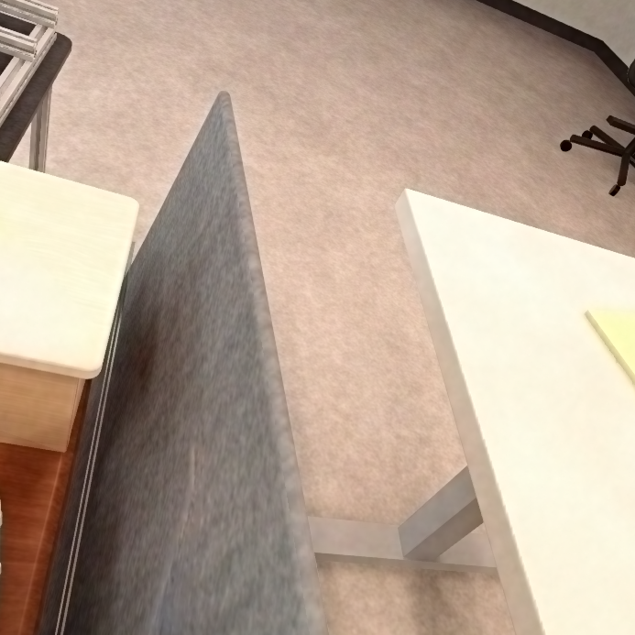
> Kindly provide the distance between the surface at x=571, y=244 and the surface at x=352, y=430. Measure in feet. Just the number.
2.4
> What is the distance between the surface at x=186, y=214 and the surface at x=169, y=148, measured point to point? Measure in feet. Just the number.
4.9
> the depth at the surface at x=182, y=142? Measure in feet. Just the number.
6.2
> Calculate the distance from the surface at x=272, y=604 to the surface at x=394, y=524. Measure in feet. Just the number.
3.5
